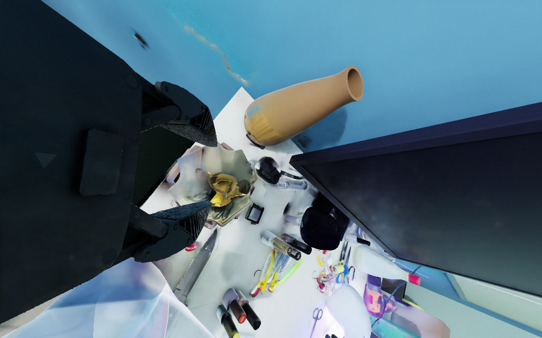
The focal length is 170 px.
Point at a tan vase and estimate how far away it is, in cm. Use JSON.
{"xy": [294, 104], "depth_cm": 25.6}
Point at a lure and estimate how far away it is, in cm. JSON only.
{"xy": [285, 275], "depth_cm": 42.8}
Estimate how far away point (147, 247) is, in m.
0.095
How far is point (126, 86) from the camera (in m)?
0.064
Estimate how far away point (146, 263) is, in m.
0.244
